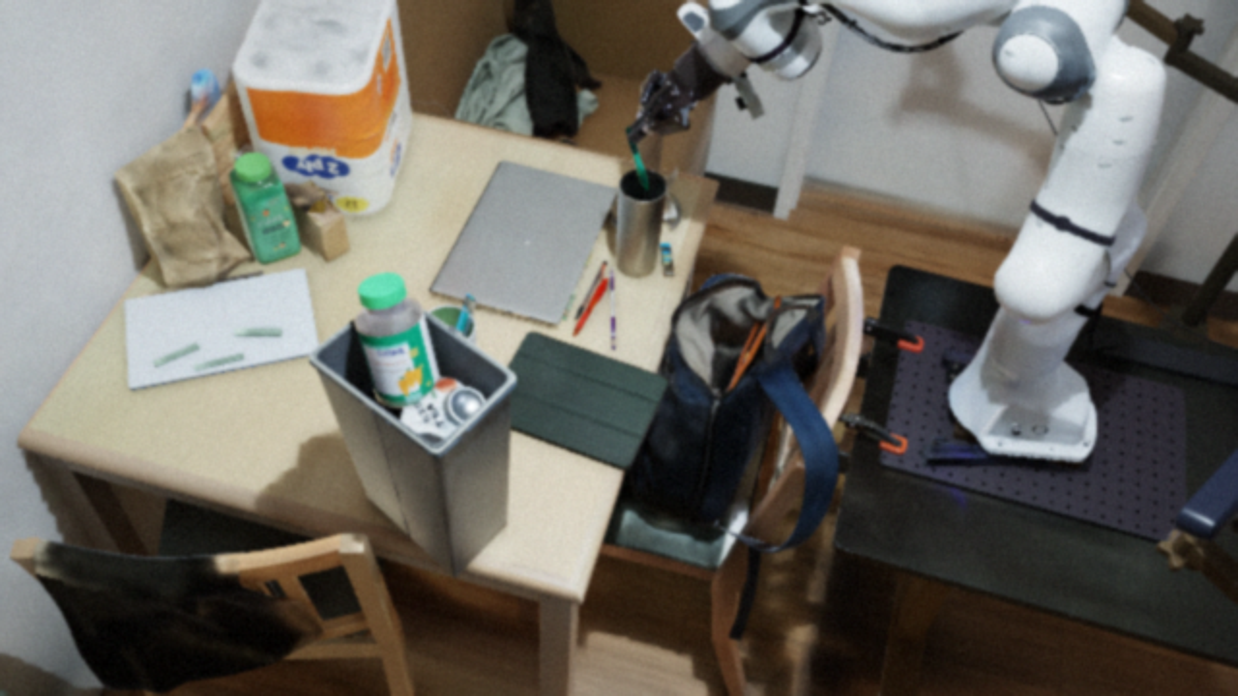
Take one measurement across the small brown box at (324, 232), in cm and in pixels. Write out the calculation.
Actual size ~ 14.3 cm
Opposite edges: (308, 181), (334, 260)
Size in the image = sqrt((334 - 308)**2 + (260 - 181)**2) = 83 px
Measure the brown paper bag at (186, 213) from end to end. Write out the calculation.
Actual size ~ 23.9 cm
Opposite edges: (155, 145), (216, 280)
Size in the image = sqrt((216 - 155)**2 + (280 - 145)**2) = 148 px
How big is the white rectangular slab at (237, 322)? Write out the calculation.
Actual size ~ 29.8 cm
Opposite edges: (125, 343), (313, 309)
Size in the image = sqrt((313 - 125)**2 + (343 - 309)**2) = 191 px
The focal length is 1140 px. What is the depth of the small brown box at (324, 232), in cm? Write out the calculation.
Distance from the camera = focal length * actual size / size in the image = 1140 * 14.3 / 83 = 196.4 cm
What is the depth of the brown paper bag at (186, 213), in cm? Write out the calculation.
Distance from the camera = focal length * actual size / size in the image = 1140 * 23.9 / 148 = 184.1 cm
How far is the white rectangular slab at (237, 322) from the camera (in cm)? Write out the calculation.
Distance from the camera = focal length * actual size / size in the image = 1140 * 29.8 / 191 = 177.9 cm
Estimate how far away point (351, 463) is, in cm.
173.2
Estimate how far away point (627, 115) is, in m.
2.72
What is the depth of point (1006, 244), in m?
3.18
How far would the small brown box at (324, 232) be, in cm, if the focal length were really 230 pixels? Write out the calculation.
Distance from the camera = focal length * actual size / size in the image = 230 * 14.3 / 83 = 39.6 cm
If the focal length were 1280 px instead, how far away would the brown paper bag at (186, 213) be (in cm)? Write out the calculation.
Distance from the camera = focal length * actual size / size in the image = 1280 * 23.9 / 148 = 206.7 cm
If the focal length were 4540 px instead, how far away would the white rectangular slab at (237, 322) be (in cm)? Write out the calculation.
Distance from the camera = focal length * actual size / size in the image = 4540 * 29.8 / 191 = 708.3 cm
